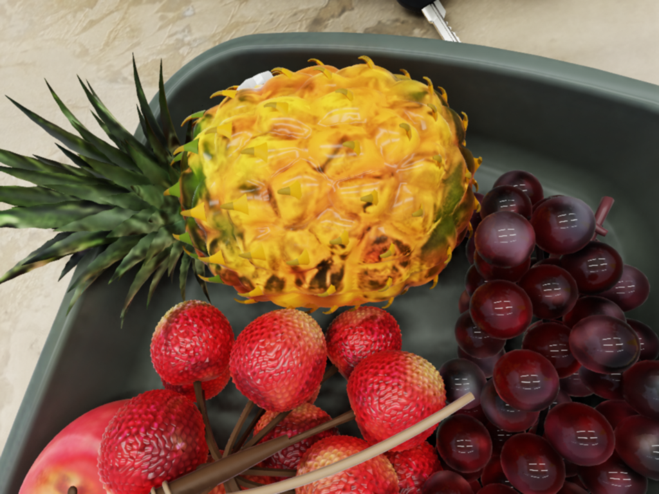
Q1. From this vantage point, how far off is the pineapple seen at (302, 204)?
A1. Somewhere near 12.8 centimeters.

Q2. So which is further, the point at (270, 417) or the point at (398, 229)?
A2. The farther one is the point at (270, 417).

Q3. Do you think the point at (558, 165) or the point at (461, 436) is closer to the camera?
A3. The point at (461, 436) is closer.

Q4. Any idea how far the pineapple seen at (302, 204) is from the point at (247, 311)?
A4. About 11.8 centimeters, straight-line.

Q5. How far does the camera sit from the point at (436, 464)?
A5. I'd say 16.2 centimeters.

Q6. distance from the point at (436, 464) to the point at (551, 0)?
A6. Around 24.7 centimeters.

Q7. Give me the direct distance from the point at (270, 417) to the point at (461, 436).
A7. It comes to 7.5 centimeters.

